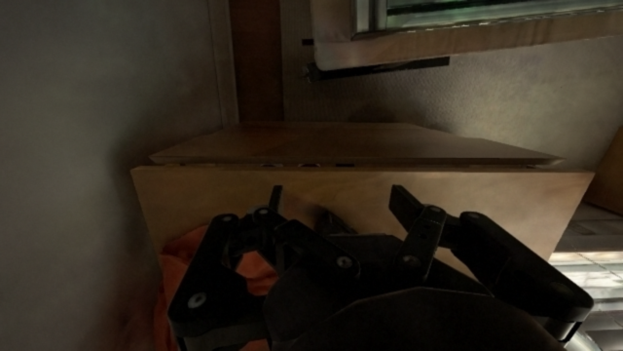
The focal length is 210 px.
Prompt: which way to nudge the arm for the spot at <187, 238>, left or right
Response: left

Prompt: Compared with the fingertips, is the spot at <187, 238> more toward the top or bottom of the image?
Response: bottom

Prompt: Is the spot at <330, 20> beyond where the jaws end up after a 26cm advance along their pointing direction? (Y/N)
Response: N

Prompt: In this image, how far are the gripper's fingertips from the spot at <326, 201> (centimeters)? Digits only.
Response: 19.7

